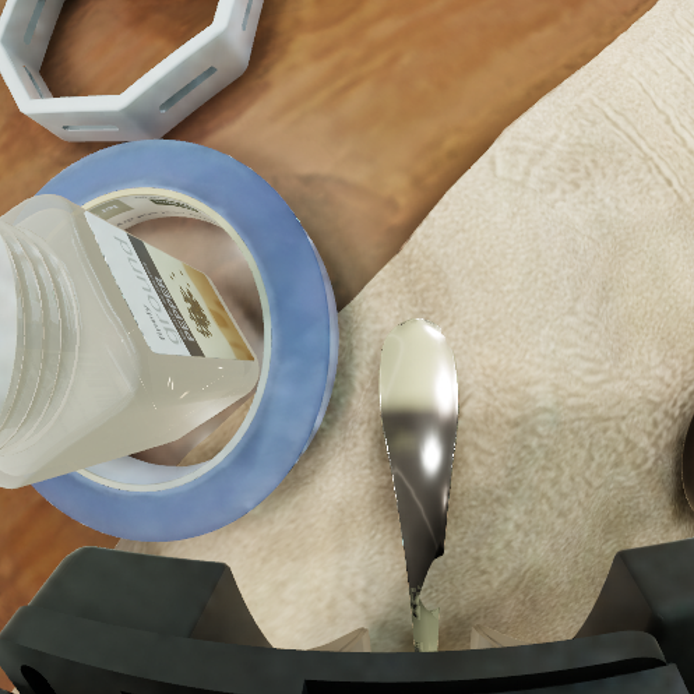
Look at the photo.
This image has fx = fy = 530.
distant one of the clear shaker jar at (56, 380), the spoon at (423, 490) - The spoon.
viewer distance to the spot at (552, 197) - 13.9 cm.
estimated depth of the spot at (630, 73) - 14.1 cm.
